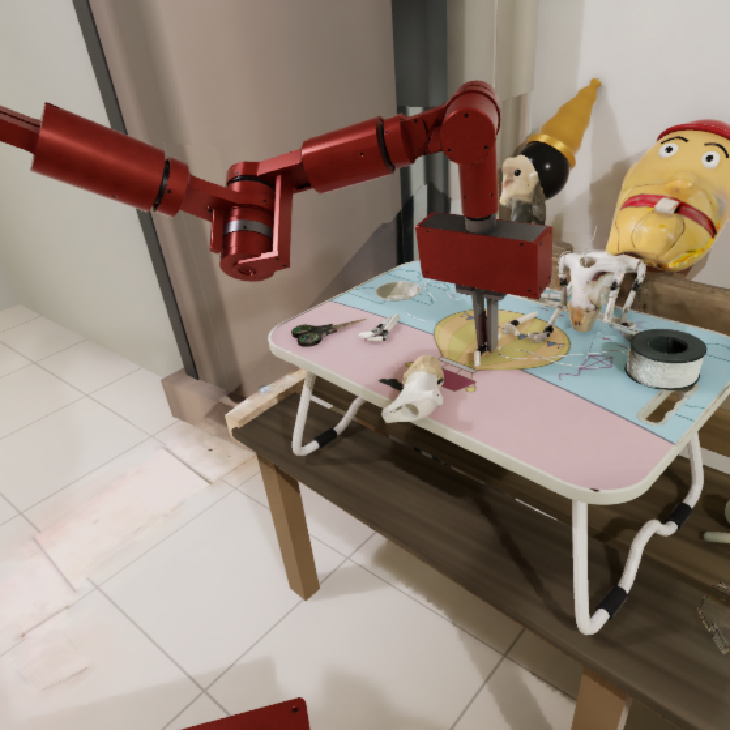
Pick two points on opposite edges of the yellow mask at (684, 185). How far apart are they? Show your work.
True size ≈ 24.1 cm
Opposite edges: (659, 268), (705, 118)
Size in pixels = √((705 - 659)² + (268 - 118)²) = 157 px
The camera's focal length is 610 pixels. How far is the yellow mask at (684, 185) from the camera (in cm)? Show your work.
Distance = focal length × true size / size in pixels = 610 × 24.1 / 157 = 93.6 cm
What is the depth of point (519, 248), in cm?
69.8
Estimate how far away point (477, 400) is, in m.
0.764
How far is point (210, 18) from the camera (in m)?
1.275
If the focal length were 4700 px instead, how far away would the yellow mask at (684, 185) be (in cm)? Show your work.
Distance = focal length × true size / size in pixels = 4700 × 24.1 / 157 = 721.5 cm
